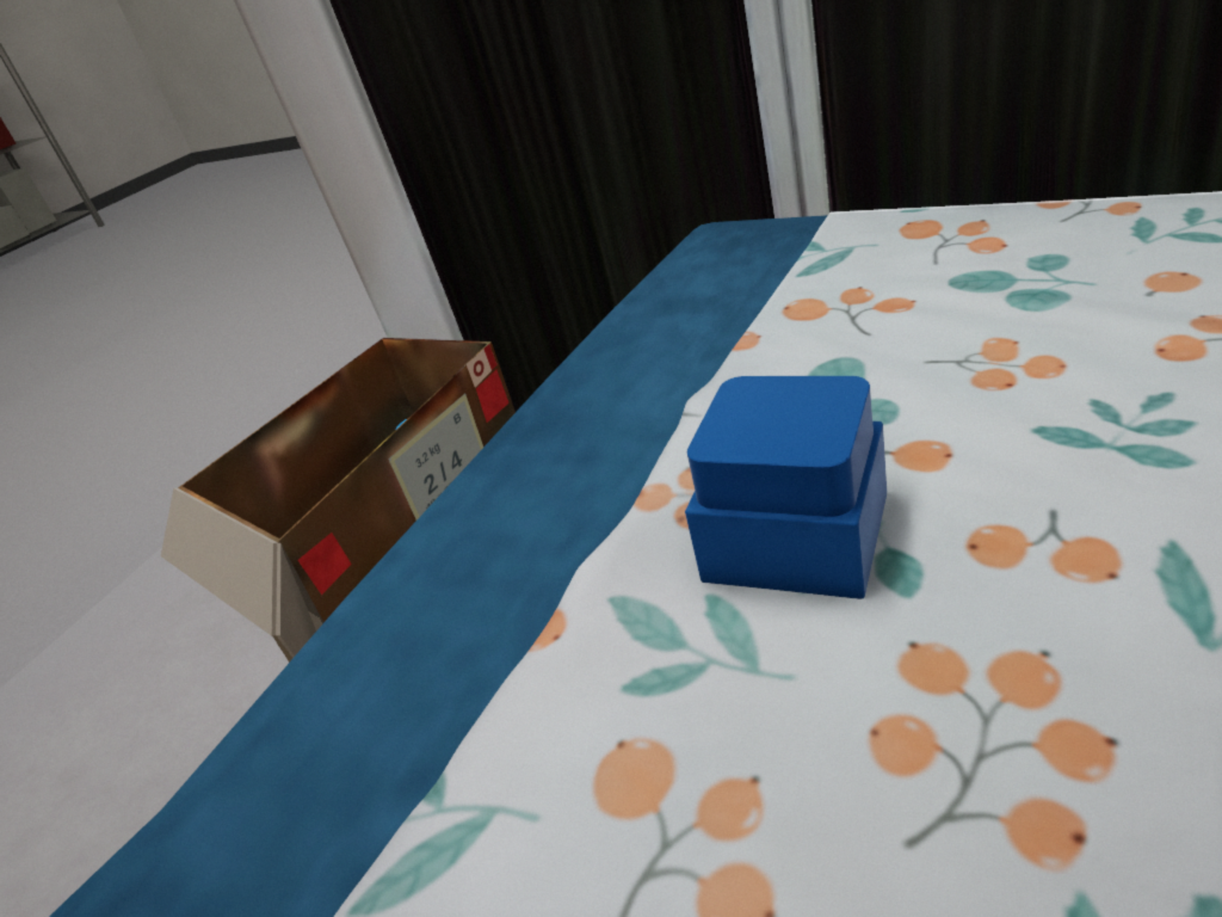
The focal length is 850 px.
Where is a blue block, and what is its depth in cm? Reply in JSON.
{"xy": [798, 480], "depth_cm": 29.0}
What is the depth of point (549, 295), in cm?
74.8
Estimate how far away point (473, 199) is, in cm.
69.6
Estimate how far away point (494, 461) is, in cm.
45.0
